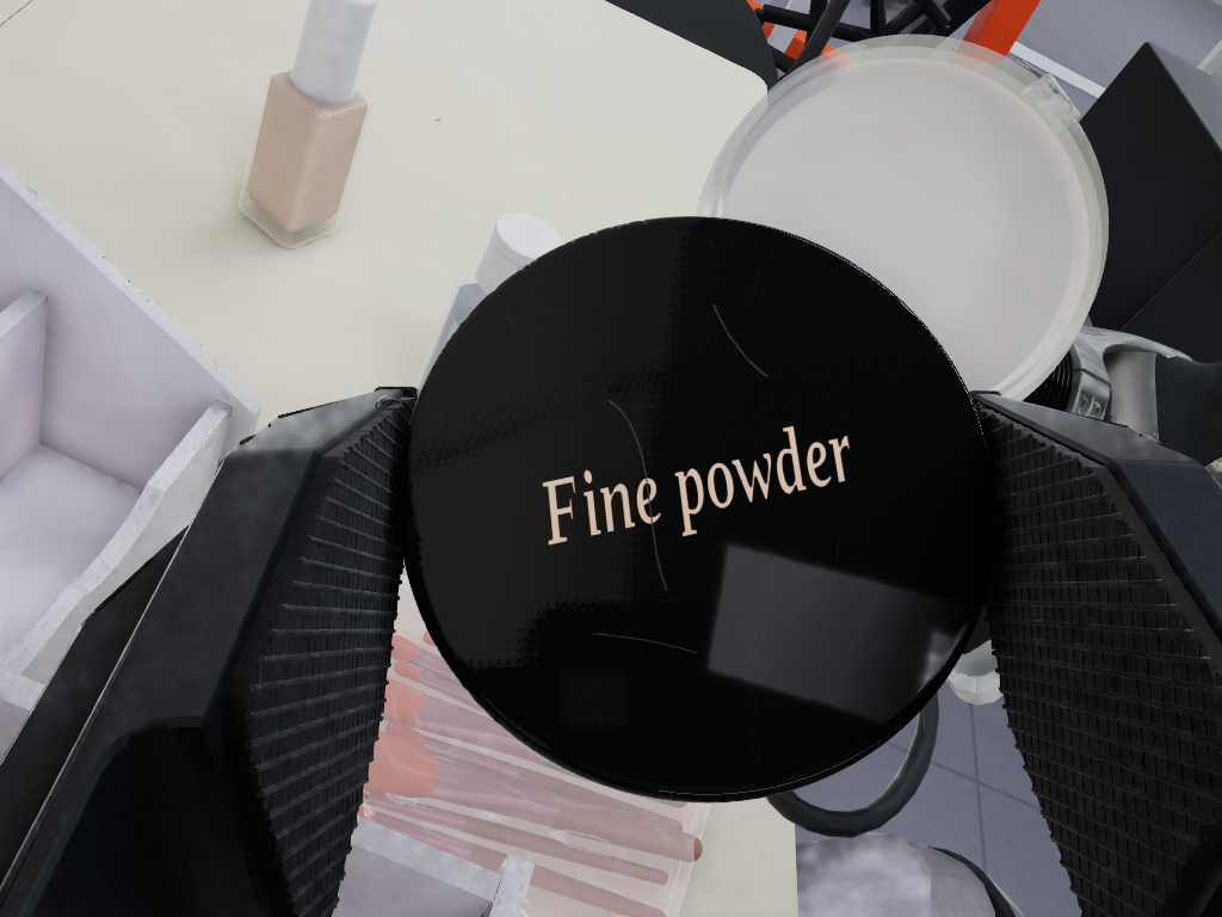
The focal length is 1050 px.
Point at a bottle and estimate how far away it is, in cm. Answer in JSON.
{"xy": [294, 185], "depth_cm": 41.9}
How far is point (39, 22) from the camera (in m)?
0.471
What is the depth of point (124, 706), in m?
0.055
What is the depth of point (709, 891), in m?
0.330
